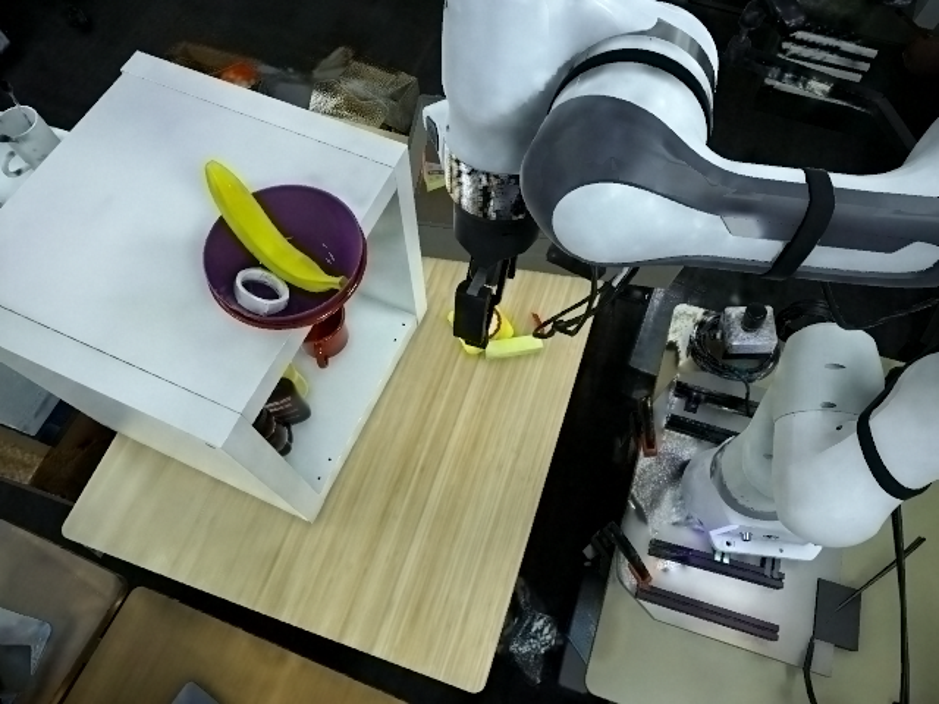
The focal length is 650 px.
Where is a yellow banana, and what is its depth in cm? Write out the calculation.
Pixel: (244, 206)
Edges: (207, 181), (325, 290)
Span in pixels = √((325 - 207)² + (290 - 181)²) = 161 px
Actual span ≈ 14.9 cm
Depth = focal length · actual span / span in pixels = 650 · 14.9 / 161 = 60.2 cm
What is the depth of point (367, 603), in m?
0.957
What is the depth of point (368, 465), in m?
1.042
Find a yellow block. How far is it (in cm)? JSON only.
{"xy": [495, 346], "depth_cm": 109.9}
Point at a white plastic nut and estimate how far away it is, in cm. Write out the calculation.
Pixel: (239, 294)
Edges: (235, 278), (287, 304)
Span in pixels = √((287 - 235)² + (304 - 278)²) = 58 px
Actual span ≈ 5.5 cm
Depth = focal length · actual span / span in pixels = 650 · 5.5 / 58 = 61.6 cm
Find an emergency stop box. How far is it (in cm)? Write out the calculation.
Pixel: (750, 341)
Edges: (743, 306), (743, 359)
Span in pixels = 359 - 306 = 53 px
Actual span ≈ 9.1 cm
Depth = focal length · actual span / span in pixels = 650 · 9.1 / 53 = 111.6 cm
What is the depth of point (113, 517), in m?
1.008
